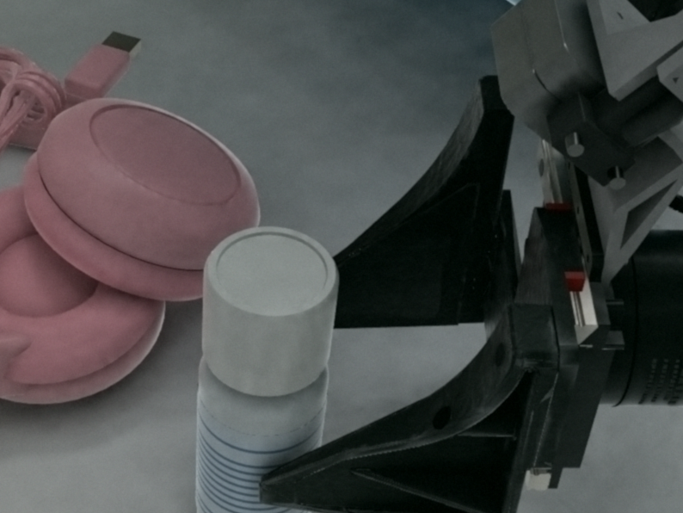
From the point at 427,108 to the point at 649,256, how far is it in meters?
0.28

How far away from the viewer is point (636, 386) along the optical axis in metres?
0.39

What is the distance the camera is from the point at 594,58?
0.34m

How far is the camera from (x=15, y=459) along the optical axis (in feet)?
1.55

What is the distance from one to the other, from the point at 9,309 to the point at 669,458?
264 mm

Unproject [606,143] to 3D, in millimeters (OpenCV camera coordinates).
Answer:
(68, -29, 324)

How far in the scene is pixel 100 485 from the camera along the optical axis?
1.537ft

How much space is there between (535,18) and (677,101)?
49 mm

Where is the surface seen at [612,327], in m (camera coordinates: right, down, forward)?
(0.076, 0.020, 0.354)

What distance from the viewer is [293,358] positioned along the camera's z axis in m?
0.38

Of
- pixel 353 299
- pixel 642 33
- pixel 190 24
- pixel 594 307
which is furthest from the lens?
pixel 190 24

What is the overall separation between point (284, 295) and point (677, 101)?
12.5 centimetres

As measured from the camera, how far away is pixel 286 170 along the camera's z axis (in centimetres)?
60.8

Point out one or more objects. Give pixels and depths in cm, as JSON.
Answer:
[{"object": "pink headphones", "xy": [93, 229], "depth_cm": 46.2}]

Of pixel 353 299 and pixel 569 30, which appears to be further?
pixel 353 299

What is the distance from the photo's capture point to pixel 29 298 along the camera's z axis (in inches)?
19.10

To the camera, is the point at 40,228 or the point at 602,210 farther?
the point at 40,228

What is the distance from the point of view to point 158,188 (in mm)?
468
